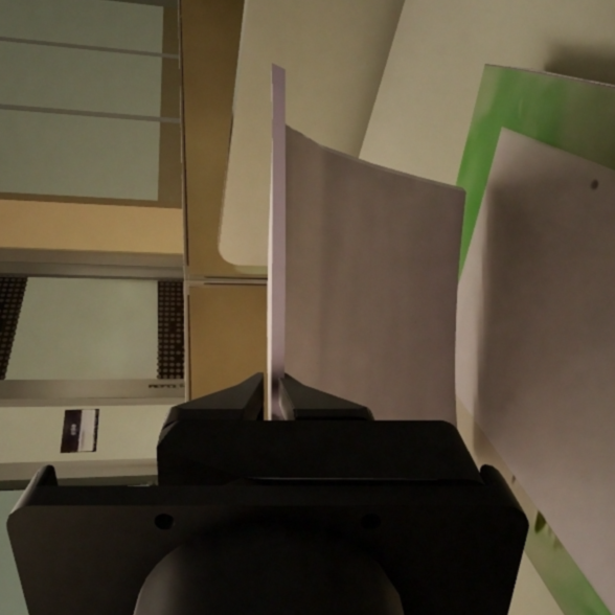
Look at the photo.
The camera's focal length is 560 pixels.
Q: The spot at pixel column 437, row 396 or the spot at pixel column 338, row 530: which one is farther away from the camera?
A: The spot at pixel column 437, row 396
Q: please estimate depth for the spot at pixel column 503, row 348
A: 423mm
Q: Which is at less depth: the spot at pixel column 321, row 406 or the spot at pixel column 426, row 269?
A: The spot at pixel column 321, row 406
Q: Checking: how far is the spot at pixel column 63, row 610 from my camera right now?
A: 113mm
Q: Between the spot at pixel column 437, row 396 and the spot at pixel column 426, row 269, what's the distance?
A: 98mm
